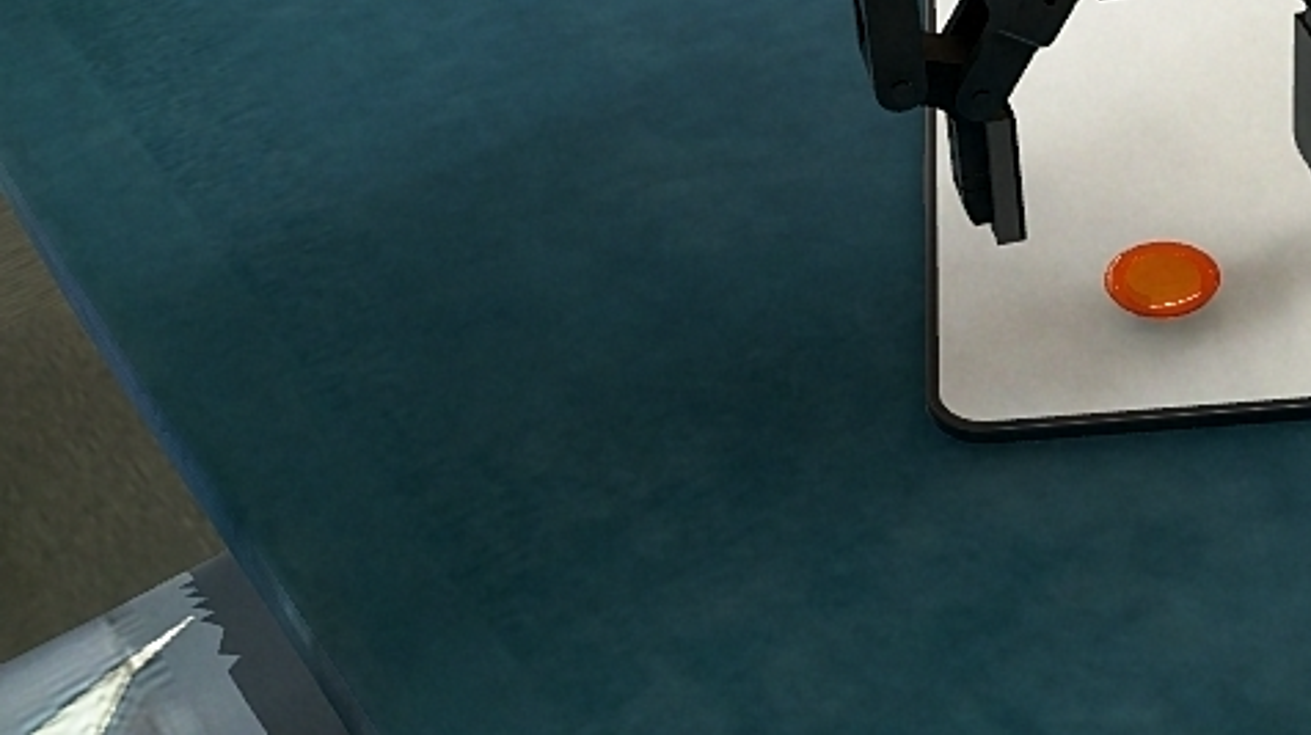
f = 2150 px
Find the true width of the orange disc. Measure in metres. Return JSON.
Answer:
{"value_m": 0.028}
